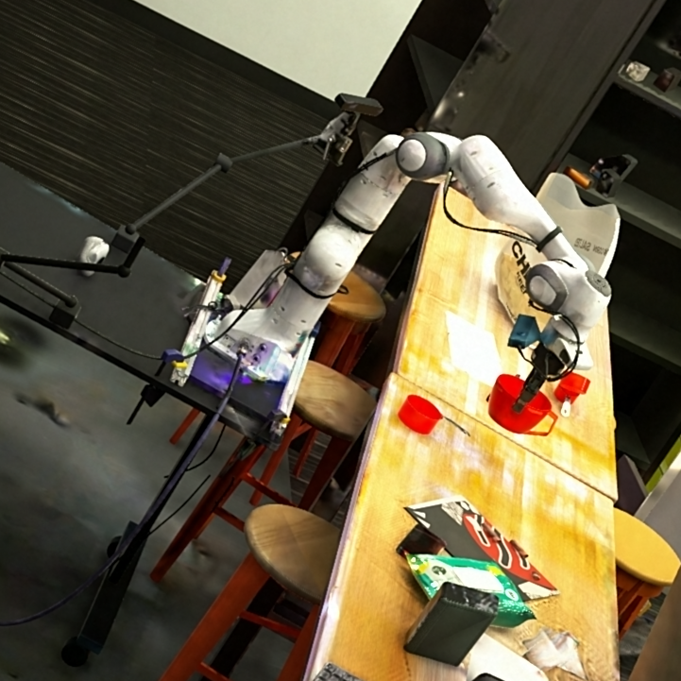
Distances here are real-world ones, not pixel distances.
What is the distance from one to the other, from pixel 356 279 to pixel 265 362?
1279 millimetres

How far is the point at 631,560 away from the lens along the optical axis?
476.6 centimetres

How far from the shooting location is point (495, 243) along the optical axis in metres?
5.354

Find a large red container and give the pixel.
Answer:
(520, 424)

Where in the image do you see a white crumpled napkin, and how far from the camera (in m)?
[553,655], 3.442 m

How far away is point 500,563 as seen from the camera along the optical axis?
3.635 meters

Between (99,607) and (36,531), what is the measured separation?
0.411 meters

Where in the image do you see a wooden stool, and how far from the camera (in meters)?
(311, 547), 3.959 meters

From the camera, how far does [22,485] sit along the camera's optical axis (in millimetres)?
4836

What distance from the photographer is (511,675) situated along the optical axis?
3298 millimetres

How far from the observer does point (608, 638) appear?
3623mm

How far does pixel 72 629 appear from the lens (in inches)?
174.01

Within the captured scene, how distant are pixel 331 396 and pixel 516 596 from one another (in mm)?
1312

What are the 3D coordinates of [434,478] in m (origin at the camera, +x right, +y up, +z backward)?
(0.198, -0.288, -3.817)

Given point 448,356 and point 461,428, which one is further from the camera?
point 448,356

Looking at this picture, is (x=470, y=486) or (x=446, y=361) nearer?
(x=470, y=486)

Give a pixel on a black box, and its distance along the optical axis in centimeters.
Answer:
(444, 639), 318.0 centimeters

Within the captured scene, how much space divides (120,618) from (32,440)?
0.707 m

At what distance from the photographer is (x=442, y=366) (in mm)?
4352

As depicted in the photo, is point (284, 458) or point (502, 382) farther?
point (284, 458)

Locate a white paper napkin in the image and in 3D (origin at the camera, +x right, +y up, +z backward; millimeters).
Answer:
(471, 346), at (328, -14, -4546)

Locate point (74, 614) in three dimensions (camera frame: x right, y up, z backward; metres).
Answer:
(-0.649, -0.667, -4.475)
